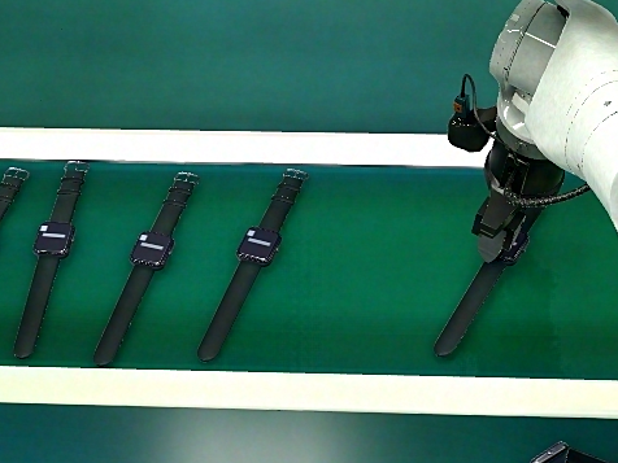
(1) Distance of point (x=146, y=153) from camera < 1 m?
Solution: no
(2) Looking at this photo, what's the depth of point (x=410, y=108)?
Solution: About 2.11 m from the camera.
(3) How far away from the viewer does point (x=587, y=161) sit?
Solution: Approximately 1.58 m.
(4) Under 1 m from the camera, point (x=83, y=188)?
Solution: no
(5) How far is point (x=146, y=153) from point (x=188, y=393)?
Solution: My estimate is 0.31 m.
(6) Along the viewing direction, how far away is point (x=236, y=248)?
Solution: It's 2.00 m away.
